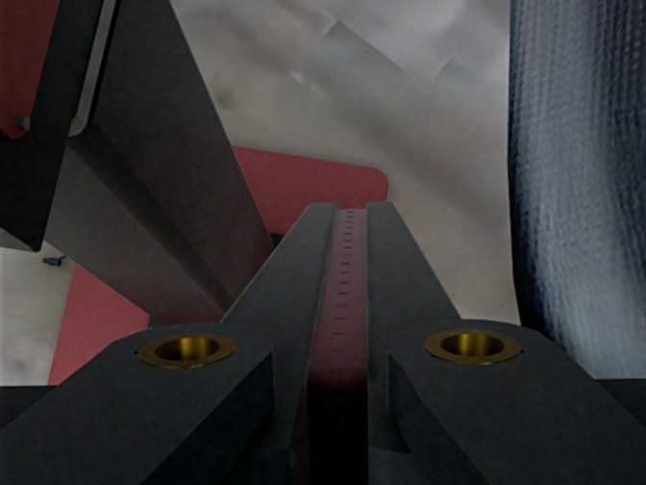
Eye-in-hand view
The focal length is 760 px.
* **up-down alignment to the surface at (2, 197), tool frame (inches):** down: 1.1
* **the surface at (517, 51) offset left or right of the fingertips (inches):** right: 1.0
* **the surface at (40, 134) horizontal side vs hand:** left
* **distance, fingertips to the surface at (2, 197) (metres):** 0.300
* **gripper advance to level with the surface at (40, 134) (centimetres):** 28.3
